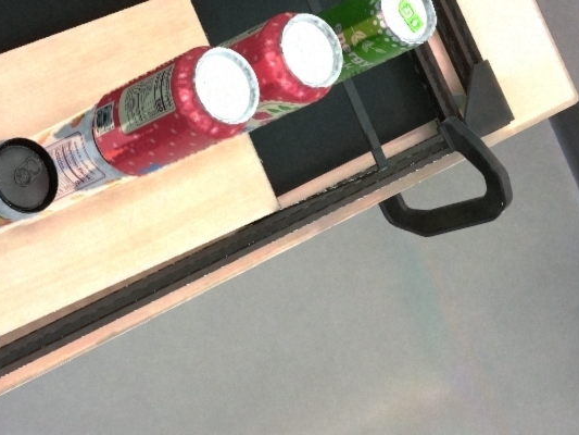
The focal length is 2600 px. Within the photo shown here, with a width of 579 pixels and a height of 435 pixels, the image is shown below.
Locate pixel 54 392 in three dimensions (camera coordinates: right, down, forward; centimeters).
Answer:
(-27.2, 20.2, 301.3)

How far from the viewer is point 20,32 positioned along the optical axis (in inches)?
81.22

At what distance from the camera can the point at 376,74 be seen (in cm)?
228.8

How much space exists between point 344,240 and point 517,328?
0.303 metres

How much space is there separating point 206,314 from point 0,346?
1.201 meters

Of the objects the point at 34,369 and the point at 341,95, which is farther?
the point at 341,95

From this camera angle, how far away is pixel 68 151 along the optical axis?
1.852 meters

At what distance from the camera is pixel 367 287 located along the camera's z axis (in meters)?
3.348

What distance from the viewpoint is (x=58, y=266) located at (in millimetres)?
1974

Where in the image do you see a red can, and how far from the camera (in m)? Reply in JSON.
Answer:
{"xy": [138, 129], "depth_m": 1.783}

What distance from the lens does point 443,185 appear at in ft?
11.407

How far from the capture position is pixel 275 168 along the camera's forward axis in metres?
2.190

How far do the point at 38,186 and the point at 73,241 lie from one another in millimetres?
199

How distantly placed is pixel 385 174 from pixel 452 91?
0.454 ft

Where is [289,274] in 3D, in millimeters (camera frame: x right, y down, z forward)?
(0, 72, 3274)

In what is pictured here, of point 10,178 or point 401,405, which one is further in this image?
point 401,405

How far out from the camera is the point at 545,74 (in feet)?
7.961

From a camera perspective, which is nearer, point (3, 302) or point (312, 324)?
point (3, 302)
